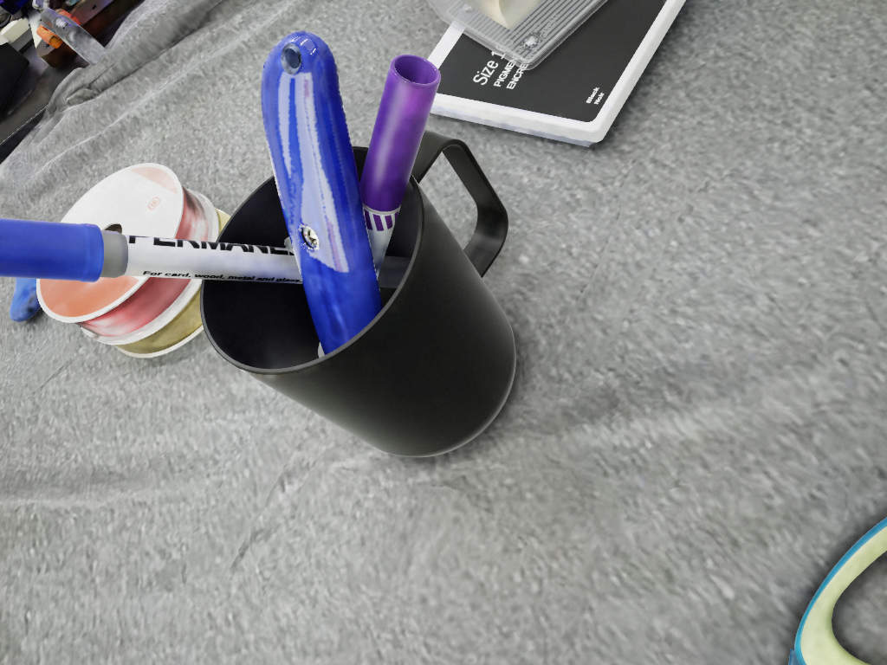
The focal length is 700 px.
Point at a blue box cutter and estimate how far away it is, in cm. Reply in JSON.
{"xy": [344, 287], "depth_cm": 22.0}
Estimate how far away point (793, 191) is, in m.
0.278
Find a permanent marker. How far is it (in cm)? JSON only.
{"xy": [125, 253], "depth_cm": 20.8}
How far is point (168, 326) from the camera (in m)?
0.369
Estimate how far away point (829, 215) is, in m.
0.267
